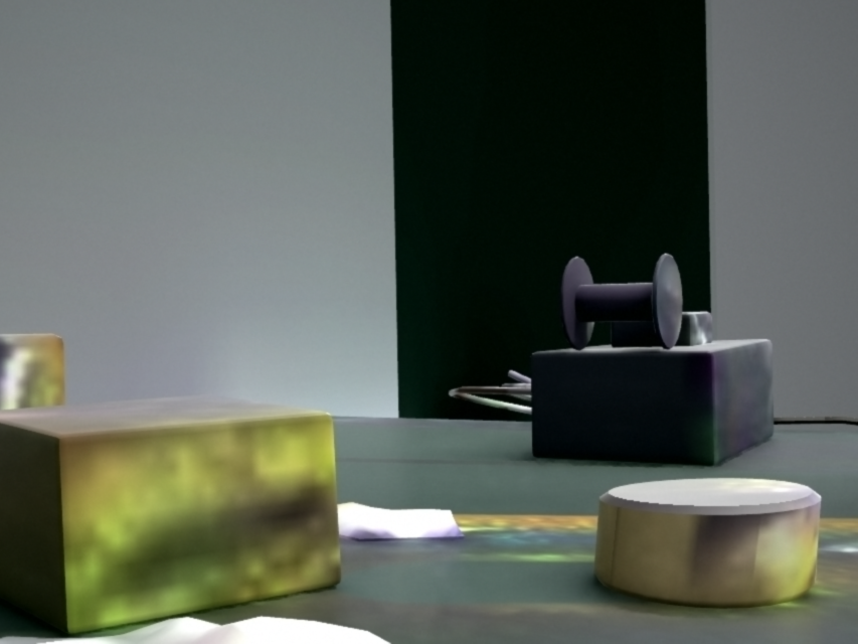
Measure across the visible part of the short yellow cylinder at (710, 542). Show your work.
Actual span ~ 7.0 cm
Endpoints: (596, 537), (817, 547)
Span in the image = sqrt((817 - 596)**2 + (547 - 537)**2) = 221 px
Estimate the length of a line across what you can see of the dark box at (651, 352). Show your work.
Actual span ~ 11.0 cm
Endpoints: (651, 283), (651, 463)
Span in the image = 463 - 283 = 180 px
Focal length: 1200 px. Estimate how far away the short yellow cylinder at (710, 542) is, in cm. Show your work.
Depth = focal length * actual span / span in the image = 1200 * 7.0 / 221 = 38.0 cm
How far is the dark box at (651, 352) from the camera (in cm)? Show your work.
Depth = focal length * actual span / span in the image = 1200 * 11.0 / 180 = 73.3 cm
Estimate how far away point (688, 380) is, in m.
0.710
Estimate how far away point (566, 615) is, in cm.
37.0
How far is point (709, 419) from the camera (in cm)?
70.4
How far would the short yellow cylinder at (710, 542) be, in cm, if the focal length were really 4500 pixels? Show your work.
Depth = focal length * actual span / span in the image = 4500 * 7.0 / 221 = 142.5 cm
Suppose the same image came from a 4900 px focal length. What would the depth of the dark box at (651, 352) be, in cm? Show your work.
Depth = focal length * actual span / span in the image = 4900 * 11.0 / 180 = 299.4 cm
